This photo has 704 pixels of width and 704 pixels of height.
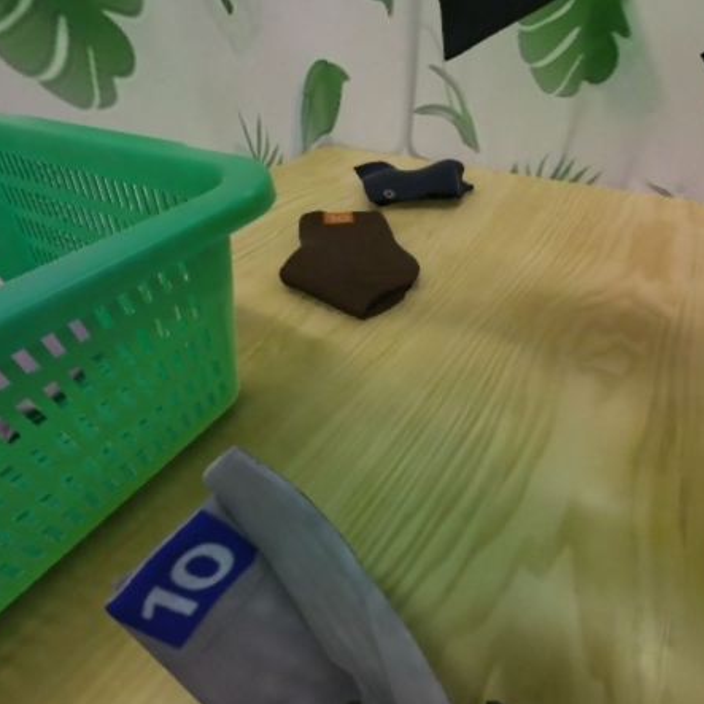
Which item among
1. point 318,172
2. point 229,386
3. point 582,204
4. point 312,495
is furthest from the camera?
point 318,172

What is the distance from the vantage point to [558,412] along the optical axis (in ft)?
0.62

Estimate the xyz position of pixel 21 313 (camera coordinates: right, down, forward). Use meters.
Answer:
(-0.070, -0.007, 0.093)

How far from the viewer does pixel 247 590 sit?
8.5 cm

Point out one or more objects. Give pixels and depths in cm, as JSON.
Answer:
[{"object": "brown sock", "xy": [359, 248], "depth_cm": 33.1}, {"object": "navy sock", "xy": [394, 188], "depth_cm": 41.6}]

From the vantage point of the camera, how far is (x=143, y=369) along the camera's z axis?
148 millimetres

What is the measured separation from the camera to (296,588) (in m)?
0.08

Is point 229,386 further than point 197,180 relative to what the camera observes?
Yes

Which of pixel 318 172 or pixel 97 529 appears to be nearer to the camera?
pixel 97 529

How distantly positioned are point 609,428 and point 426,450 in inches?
3.74

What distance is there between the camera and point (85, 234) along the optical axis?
0.793 feet

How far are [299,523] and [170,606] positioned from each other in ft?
0.11

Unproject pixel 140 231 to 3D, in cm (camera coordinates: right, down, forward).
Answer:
(-5.7, -3.2, 11.9)

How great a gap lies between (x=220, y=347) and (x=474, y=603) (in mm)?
149

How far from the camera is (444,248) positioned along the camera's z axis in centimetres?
34.0

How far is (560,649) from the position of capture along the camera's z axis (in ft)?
0.36

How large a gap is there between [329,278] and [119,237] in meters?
0.18

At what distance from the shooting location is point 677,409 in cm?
18.2
